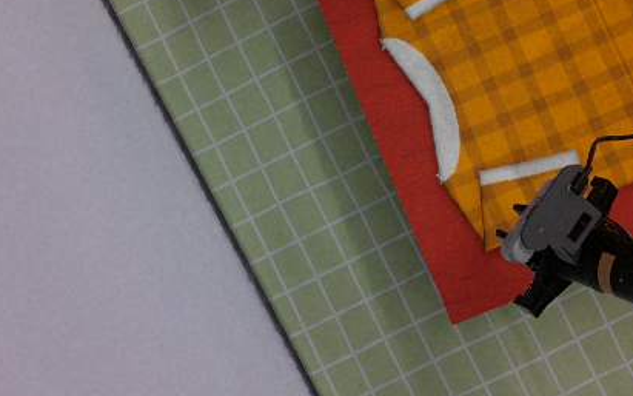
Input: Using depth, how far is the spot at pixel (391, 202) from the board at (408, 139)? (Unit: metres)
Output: 0.10
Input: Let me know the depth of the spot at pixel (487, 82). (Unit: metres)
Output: 1.25
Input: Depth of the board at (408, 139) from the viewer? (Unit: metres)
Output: 1.26
